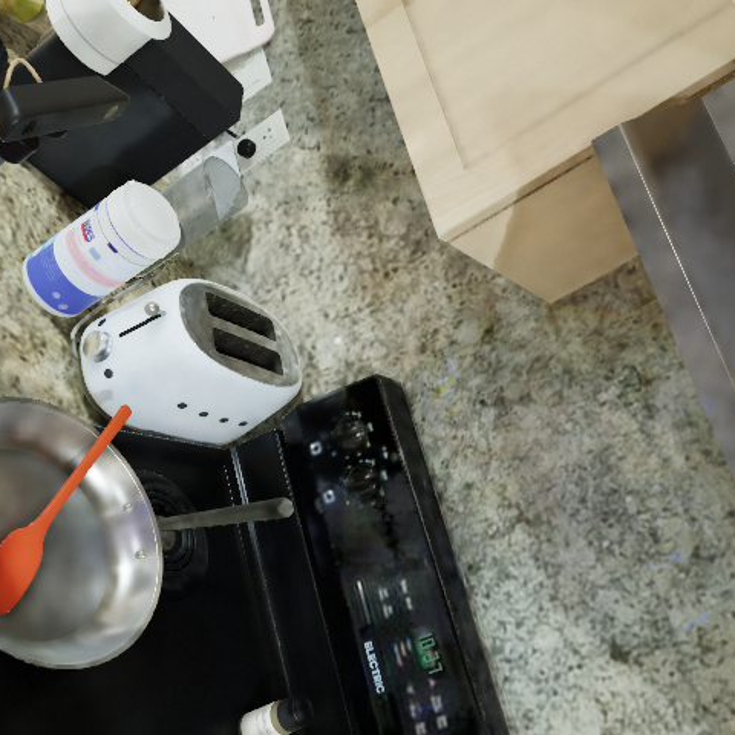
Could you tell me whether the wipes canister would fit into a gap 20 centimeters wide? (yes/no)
Yes.
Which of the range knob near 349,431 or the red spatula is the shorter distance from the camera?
The red spatula.
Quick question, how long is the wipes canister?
23 centimeters.
